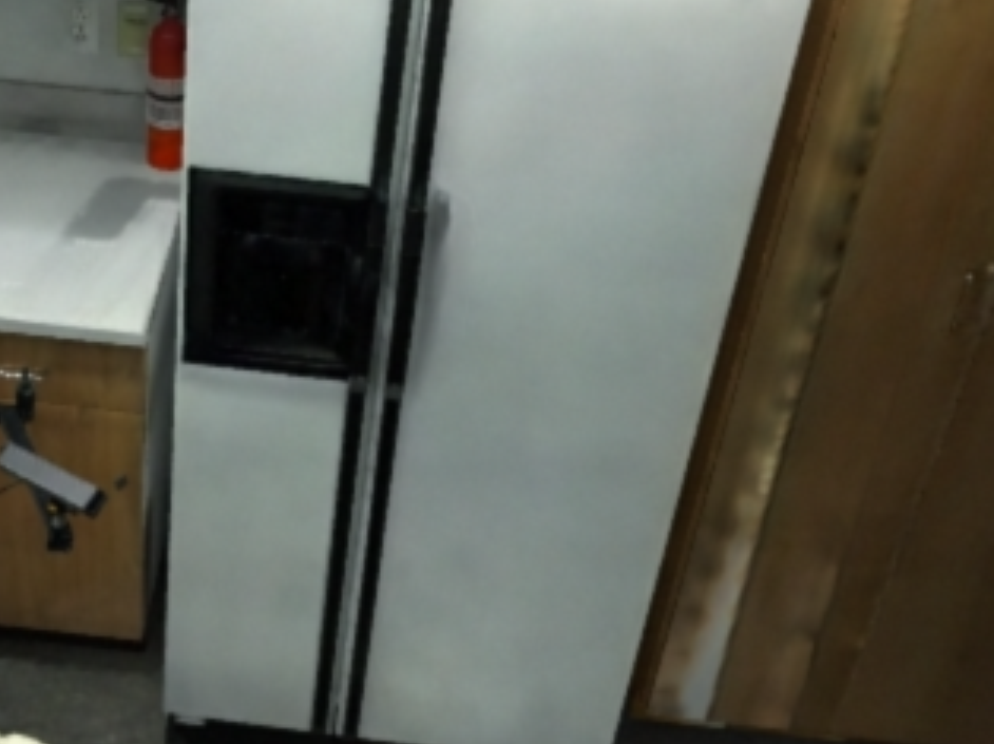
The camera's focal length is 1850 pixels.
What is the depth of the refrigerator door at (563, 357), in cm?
288.8
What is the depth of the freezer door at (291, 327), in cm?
290.1
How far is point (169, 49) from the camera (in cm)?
335.9
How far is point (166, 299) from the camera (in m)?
3.389
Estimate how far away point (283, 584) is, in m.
3.241
